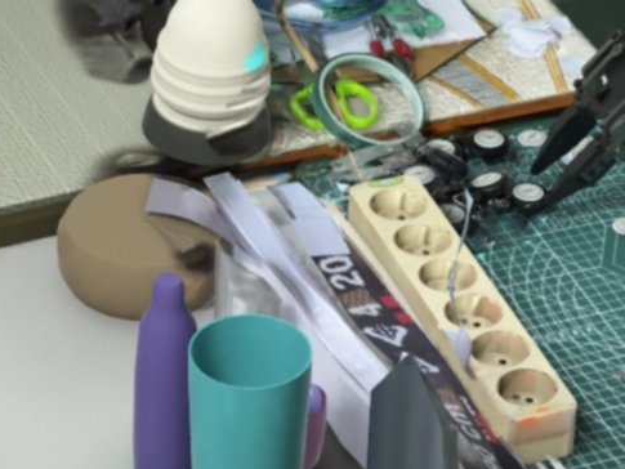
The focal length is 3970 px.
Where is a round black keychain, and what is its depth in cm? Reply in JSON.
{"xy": [530, 197], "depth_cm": 284.6}
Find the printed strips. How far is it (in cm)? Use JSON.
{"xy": [382, 321], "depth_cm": 269.6}
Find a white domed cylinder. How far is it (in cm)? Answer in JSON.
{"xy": [200, 79], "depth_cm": 281.2}
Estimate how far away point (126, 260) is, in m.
2.73
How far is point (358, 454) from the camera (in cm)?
262.7
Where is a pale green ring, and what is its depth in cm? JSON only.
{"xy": [410, 86], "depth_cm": 292.6}
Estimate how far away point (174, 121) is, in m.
2.84
